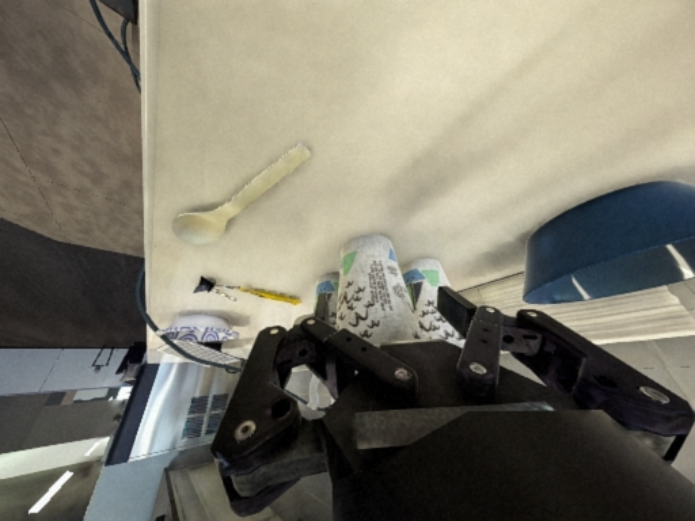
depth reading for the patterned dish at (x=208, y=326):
0.406 metres
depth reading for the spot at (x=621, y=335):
0.260 metres
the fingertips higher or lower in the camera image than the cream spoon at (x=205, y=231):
lower
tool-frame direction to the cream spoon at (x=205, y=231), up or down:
up
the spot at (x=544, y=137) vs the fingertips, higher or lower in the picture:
higher
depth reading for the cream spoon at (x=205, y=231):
0.189 metres
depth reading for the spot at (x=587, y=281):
0.263 metres
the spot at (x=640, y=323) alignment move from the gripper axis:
0.339 metres right, 0.072 metres down
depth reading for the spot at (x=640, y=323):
0.251 metres
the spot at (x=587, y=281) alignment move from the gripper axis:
0.289 metres right, 0.026 metres down
